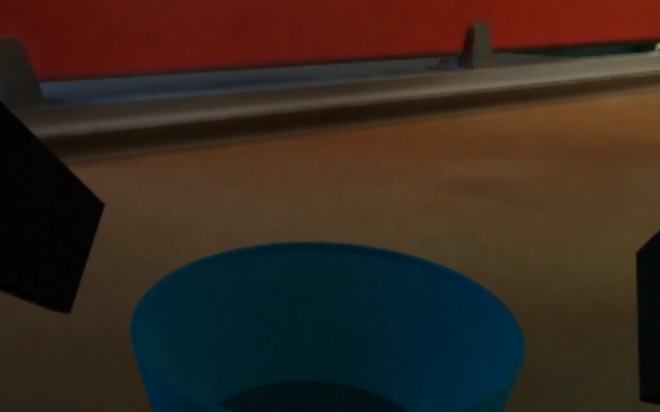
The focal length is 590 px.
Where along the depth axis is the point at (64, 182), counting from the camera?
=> 12 centimetres.
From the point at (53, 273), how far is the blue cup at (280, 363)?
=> Around 7 centimetres, point to point.
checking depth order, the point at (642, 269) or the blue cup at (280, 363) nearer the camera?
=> the point at (642, 269)
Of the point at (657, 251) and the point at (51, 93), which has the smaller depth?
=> The point at (657, 251), by the look of it.
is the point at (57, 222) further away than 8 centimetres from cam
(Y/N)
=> Y
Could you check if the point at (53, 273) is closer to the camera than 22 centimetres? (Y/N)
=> Y
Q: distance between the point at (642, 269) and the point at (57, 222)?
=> Straight line: 11 centimetres.
